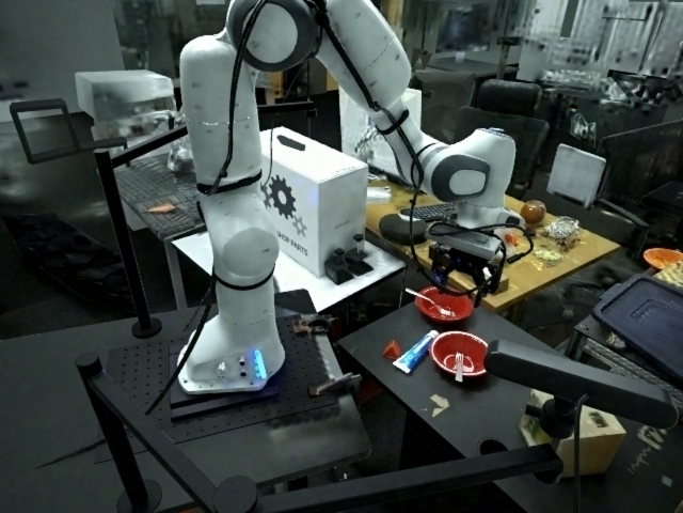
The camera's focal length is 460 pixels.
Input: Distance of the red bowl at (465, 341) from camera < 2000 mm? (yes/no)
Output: yes
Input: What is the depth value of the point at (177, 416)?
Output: That's 879 mm.
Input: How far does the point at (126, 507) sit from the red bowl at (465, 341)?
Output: My estimate is 947 mm.
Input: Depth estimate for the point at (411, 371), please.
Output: 1288 mm or so.
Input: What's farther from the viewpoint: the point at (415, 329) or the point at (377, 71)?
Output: The point at (415, 329) is further away.
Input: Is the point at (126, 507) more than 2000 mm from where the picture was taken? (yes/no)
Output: no
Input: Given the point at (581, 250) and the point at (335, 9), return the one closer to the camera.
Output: The point at (335, 9) is nearer.
